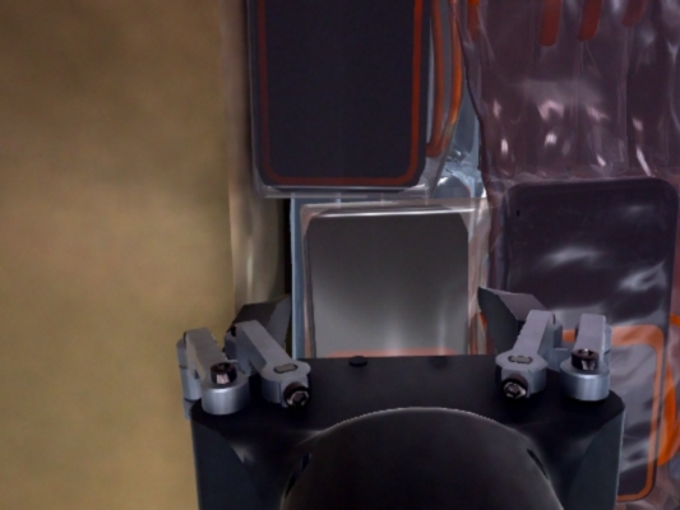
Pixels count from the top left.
1. How far is point (200, 97) from me, looking through this camera?
(a) 0.179 meters
(b) 0.357 meters
(a)
2. Looking at this photo, what's the depth of point (401, 421)?
(a) 0.154 meters
(b) 0.090 meters
(b)
3. Which is at less depth: point (619, 455) or point (231, 195)?
(a) point (619, 455)
(b) point (231, 195)
(a)
4. Estimate the camera's range to point (220, 54).
(a) 0.177 meters
(b) 0.115 meters
(a)
5. What is the depth value of point (163, 177)?
(a) 0.360 meters
(b) 0.257 meters
(c) 0.183 meters
(c)
6. Distance from camera to point (362, 481): does it exceed 0.06 meters?
(a) No
(b) Yes
(b)
7. How distant is point (231, 195) from point (362, 481)?
(a) 0.193 meters
(b) 0.131 meters
(c) 0.283 meters
(b)
